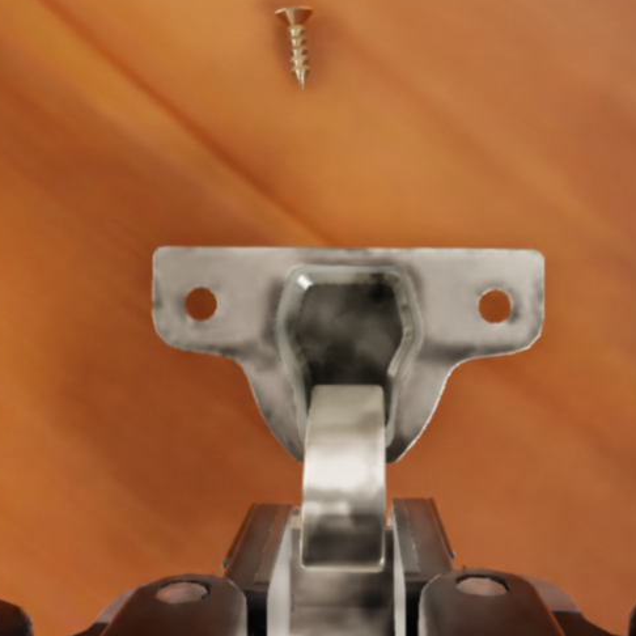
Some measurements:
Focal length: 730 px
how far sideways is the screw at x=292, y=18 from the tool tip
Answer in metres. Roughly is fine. left 0.01 metres
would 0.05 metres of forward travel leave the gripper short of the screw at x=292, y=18 no
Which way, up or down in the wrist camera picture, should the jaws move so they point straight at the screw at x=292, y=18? up
